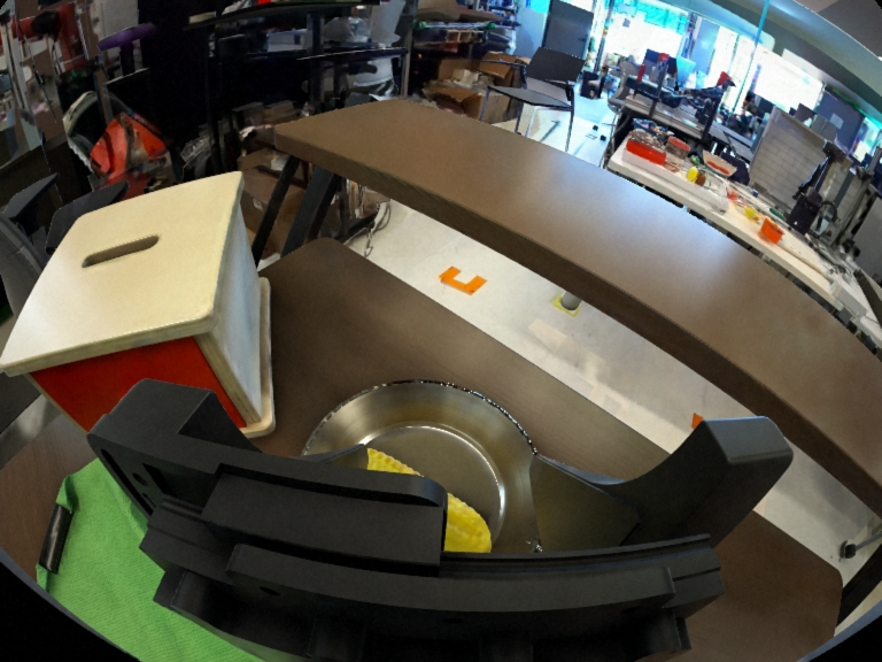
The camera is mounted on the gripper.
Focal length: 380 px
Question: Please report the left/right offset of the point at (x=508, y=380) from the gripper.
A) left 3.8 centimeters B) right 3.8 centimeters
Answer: B

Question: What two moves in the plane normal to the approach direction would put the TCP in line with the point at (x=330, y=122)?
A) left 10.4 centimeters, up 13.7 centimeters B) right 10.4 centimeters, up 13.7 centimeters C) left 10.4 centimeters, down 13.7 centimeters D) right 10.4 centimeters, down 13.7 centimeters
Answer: A

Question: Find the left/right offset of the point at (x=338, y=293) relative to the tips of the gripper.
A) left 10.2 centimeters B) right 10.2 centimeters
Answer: A

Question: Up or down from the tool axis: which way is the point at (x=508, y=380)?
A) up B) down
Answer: B

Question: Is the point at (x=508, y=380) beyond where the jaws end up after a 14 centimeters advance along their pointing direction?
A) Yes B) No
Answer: B

